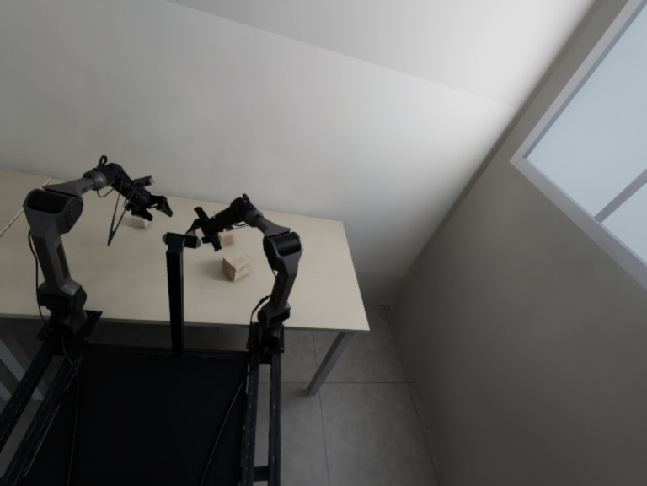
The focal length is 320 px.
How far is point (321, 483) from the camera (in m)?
1.514
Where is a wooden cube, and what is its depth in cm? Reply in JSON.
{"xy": [235, 271], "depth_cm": 124.6}
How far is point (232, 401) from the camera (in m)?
0.966
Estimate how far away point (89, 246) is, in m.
1.220
